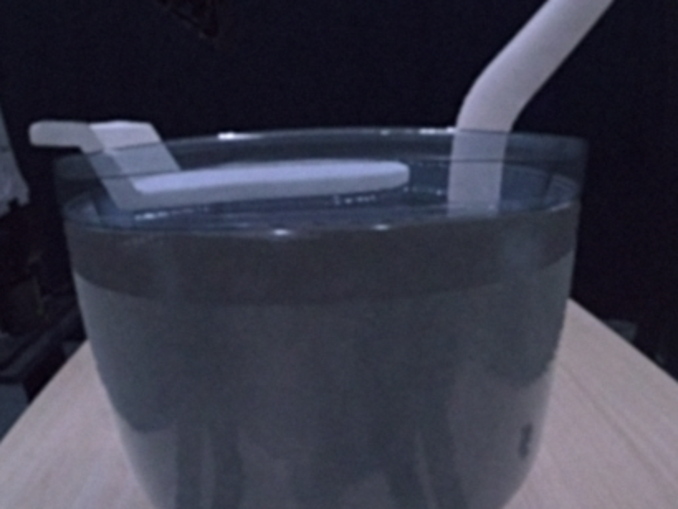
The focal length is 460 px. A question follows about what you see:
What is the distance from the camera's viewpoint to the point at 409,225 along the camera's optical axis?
46mm

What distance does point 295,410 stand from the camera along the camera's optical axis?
0.050 m

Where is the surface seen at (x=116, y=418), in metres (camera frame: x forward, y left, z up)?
(0.067, 0.038, -0.026)

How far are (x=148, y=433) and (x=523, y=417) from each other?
0.056 m

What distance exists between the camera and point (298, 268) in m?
0.045

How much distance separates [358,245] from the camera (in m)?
0.045

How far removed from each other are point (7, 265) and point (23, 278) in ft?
0.137

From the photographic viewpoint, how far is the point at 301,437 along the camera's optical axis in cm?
5.0

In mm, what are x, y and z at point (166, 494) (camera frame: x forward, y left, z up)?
(62, 28, -37)

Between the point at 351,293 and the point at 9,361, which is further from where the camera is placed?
the point at 9,361

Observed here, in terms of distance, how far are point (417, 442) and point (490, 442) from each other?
0.013 m

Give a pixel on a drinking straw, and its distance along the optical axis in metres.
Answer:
(579,2), 0.077 metres

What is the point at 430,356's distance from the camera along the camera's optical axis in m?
0.050

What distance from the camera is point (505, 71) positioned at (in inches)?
3.20

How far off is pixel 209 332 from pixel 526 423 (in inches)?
1.95

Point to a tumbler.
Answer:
(300, 478)

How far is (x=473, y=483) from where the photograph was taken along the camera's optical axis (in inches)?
2.32

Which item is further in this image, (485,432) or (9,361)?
(9,361)
